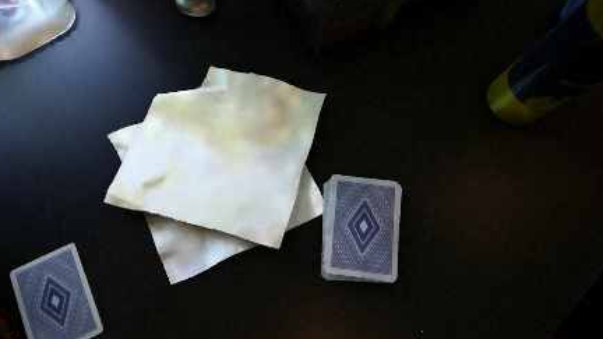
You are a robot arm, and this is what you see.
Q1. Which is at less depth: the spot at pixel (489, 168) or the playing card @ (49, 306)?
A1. Looks like the playing card @ (49, 306).

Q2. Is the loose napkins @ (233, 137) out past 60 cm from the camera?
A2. no

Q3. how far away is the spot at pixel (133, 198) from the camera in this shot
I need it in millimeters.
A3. It's 262 mm away.

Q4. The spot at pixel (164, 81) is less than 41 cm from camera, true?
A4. yes

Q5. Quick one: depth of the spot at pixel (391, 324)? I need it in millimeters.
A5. Looks like 261 mm.

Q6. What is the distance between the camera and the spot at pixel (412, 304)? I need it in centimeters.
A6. Approximately 26.8 cm.

